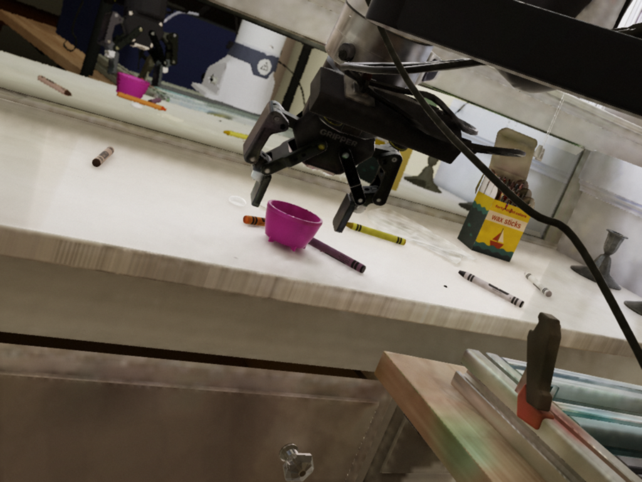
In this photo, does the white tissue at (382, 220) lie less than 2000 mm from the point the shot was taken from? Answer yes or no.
yes
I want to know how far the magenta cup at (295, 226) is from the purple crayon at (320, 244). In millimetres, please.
around 62 mm
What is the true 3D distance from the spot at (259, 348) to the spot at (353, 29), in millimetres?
around 303 mm
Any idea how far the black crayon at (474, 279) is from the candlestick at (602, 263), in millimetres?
around 498 mm
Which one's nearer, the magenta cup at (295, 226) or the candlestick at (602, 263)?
the magenta cup
